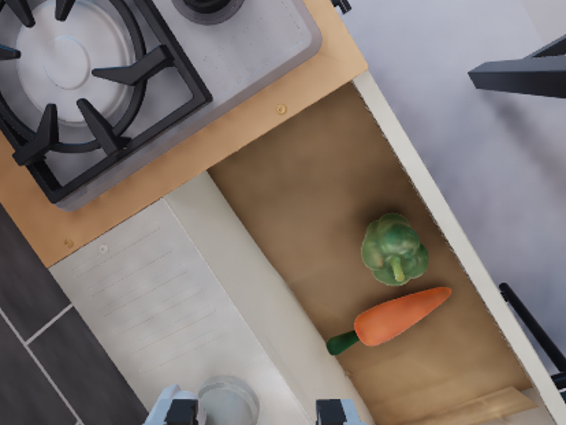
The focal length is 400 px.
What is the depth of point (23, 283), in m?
0.29
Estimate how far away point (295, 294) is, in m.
0.39
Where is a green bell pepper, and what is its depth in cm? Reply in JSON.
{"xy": [388, 265], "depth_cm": 31.0}
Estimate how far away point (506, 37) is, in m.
0.69
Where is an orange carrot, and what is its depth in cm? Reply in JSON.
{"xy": [387, 325], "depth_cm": 34.7}
